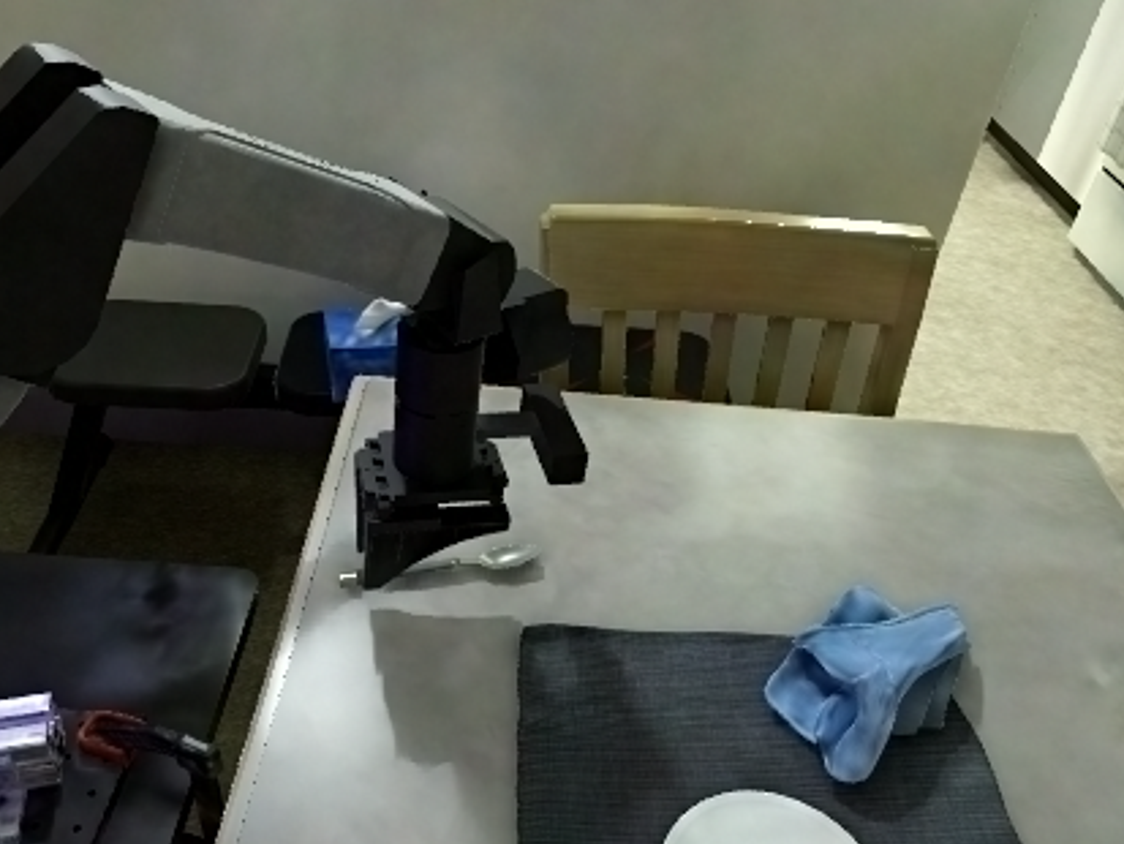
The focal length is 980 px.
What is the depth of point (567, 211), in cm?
101.6
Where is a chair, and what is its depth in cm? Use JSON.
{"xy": [605, 240], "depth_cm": 102.1}
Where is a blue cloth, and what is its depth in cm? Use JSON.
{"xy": [869, 687], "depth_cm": 65.9}
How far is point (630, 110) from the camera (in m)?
1.648
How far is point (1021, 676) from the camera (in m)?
0.757
